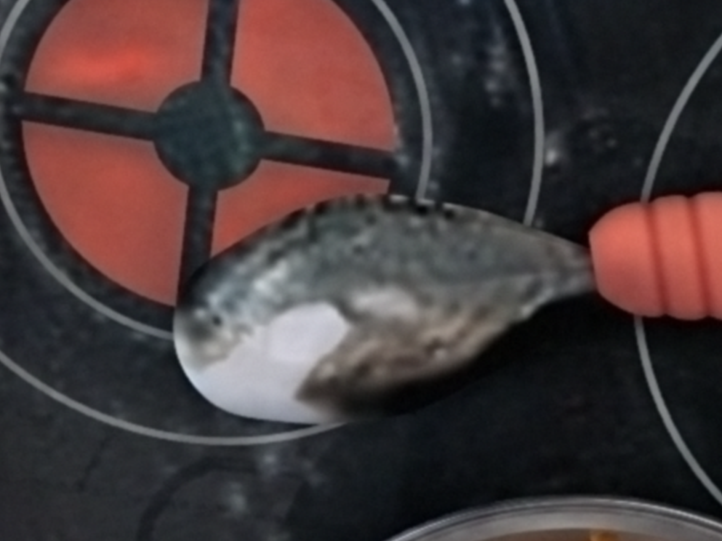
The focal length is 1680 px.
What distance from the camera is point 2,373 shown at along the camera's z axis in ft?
0.81

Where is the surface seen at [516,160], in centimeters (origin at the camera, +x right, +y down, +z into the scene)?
(2.1, -1.5, 23.2)

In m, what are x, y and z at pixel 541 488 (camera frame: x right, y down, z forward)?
(0.027, 0.032, 0.247)

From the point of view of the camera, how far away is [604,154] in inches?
9.07

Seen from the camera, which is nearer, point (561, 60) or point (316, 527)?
point (561, 60)

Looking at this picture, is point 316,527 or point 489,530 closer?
point 489,530

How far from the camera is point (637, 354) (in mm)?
239

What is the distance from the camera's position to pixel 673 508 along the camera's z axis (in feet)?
0.70

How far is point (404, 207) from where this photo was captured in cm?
23.3

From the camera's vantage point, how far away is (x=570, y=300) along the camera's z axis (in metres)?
0.23

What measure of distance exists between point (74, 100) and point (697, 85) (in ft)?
0.28

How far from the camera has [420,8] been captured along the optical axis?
8.92 inches

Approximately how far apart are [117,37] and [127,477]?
6.5 centimetres

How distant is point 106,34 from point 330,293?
1.81 inches

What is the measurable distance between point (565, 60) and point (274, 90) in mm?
40

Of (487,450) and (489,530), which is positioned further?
(487,450)

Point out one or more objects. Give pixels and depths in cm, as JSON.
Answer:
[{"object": "spoon", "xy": [284, 303], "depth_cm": 23.3}]

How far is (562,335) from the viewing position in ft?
0.78
